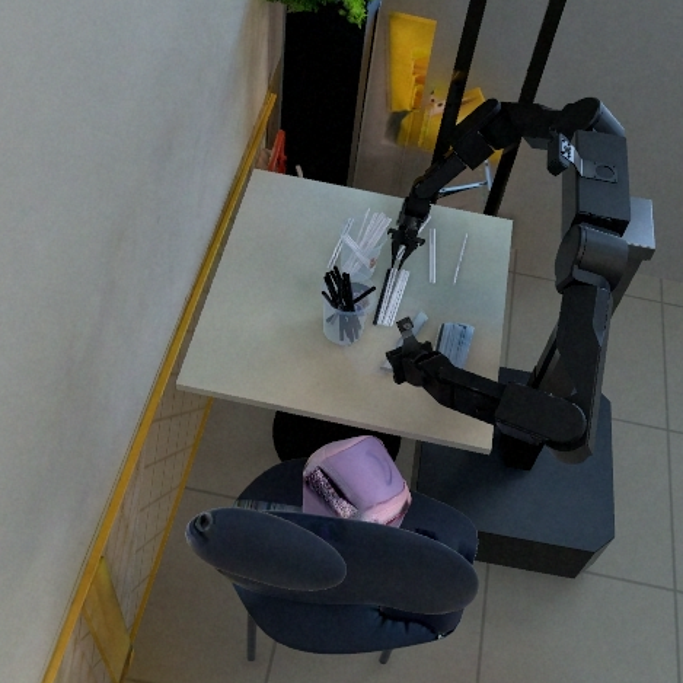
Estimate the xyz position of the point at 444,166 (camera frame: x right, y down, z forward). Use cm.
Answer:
(27.5, -46.5, 234.9)

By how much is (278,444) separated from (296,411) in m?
0.80

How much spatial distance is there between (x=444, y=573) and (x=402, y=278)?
0.86 metres

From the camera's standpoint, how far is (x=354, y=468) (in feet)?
6.87

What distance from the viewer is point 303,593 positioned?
2136 mm

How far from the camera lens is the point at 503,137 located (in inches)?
90.84

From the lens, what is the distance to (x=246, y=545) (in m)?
1.72

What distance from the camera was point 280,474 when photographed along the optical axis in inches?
95.12

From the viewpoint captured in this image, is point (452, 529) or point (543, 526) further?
point (543, 526)

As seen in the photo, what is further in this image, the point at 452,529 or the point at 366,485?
the point at 452,529

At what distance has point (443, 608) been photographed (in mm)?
2101

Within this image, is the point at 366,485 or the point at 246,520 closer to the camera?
the point at 246,520

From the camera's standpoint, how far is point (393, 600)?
208.4 centimetres

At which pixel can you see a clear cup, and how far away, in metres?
(342, 328), 2.252 metres

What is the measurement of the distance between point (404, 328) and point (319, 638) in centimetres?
82.6

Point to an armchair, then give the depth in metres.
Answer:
(392,584), 2.006 metres

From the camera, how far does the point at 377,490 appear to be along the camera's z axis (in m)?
2.06

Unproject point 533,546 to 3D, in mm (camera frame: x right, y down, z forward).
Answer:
(570, 609, 2640)

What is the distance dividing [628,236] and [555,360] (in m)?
0.49
